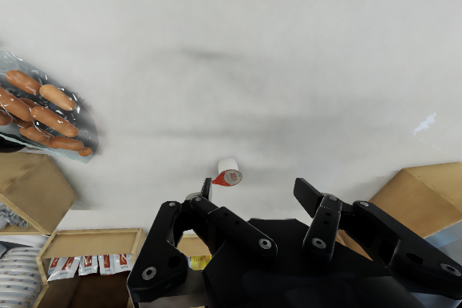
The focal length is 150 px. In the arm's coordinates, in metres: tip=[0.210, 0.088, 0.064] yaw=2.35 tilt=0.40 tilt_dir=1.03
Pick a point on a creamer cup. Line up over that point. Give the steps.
Creamer cup: pixel (227, 174)
Going straight down, the gripper lands at: (241, 148)
Gap right in the picture ≈ -0.023 m
Gap up in the picture ≈ -0.019 m
Picture right, in the arm's axes = (cos(yaw), sin(yaw)) = (cos(2.35), sin(2.35)) = (-0.703, 0.711)
Picture up, in the arm's axes = (-sin(yaw), cos(yaw)) = (-0.711, -0.703)
Move = gap right × picture right + gap up × picture up = -0.023 × (-0.703, 0.711) + (-0.019) × (-0.711, -0.703) = (0.030, -0.003) m
New position = tip + move = (0.210, 0.088) + (0.030, -0.003) = (0.240, 0.085) m
Length of the move = √(0.030² + (-0.003)²) = 0.030 m
Lined up before moving (within 0.02 m)? 0.030 ≥ 0.02, so no
